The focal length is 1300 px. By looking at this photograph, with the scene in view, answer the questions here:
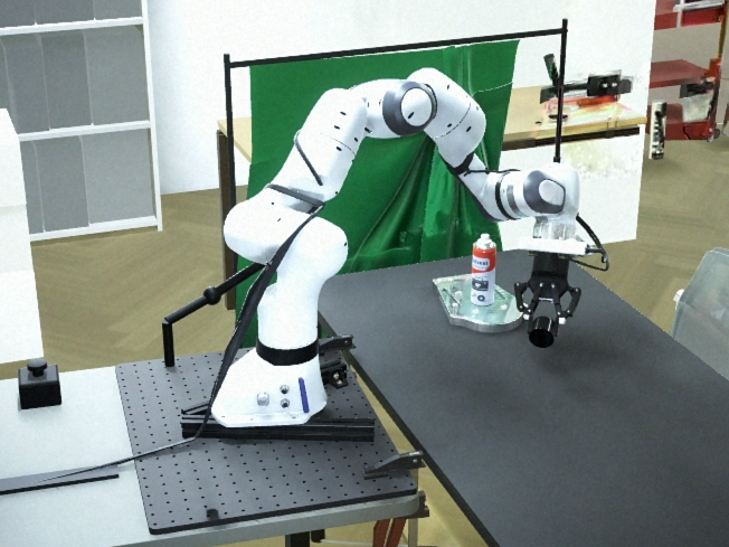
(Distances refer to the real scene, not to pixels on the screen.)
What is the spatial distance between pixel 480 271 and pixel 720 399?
0.611 metres

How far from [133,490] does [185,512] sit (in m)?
0.138

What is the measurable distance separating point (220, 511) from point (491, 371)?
744mm

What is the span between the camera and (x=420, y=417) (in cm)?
253.5

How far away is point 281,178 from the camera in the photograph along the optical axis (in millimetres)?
2350

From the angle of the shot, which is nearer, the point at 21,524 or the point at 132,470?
the point at 21,524

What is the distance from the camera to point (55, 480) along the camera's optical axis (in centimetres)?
230.6

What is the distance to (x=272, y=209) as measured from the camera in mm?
2342

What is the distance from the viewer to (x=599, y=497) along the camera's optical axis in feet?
7.480

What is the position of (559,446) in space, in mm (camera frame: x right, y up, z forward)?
(365, -325, 2435)

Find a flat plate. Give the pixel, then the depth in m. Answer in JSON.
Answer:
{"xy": [450, 299], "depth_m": 2.993}

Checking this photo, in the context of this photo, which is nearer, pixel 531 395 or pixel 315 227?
pixel 315 227

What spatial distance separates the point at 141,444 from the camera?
7.912ft

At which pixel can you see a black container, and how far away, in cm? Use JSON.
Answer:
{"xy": [546, 323], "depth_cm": 265.6}

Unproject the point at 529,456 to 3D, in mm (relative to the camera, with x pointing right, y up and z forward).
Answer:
(305, -339, 2402)

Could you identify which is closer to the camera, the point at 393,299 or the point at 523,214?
the point at 523,214

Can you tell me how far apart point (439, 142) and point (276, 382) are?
0.569m

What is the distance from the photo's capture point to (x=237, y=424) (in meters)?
2.403

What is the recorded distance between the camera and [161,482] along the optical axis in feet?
7.513
